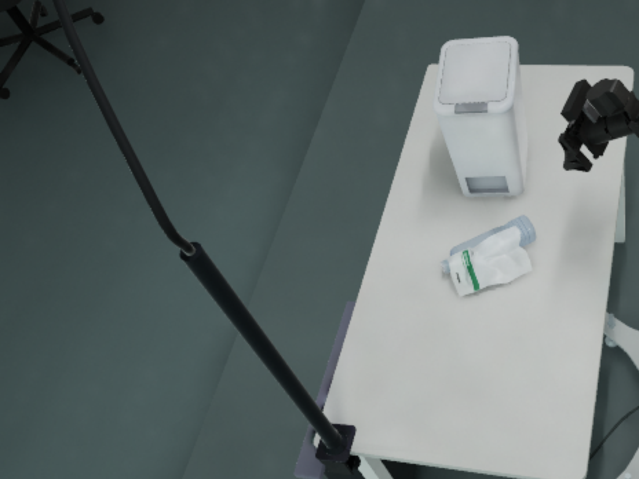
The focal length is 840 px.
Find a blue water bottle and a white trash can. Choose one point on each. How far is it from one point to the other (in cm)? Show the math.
Blue water bottle: pixel (526, 234), depth ≈ 203.1 cm
White trash can: pixel (474, 124), depth ≈ 193.2 cm
Difference across the image ≈ 28.2 cm
Depth difference = 203.1 - 193.2 = 9.9 cm
Total distance = √(difference across the image² + depth difference²) = √(28.2² + 9.9²) = 29.9 cm
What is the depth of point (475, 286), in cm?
201.0
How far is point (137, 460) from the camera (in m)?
2.794
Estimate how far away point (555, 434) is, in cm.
178.4
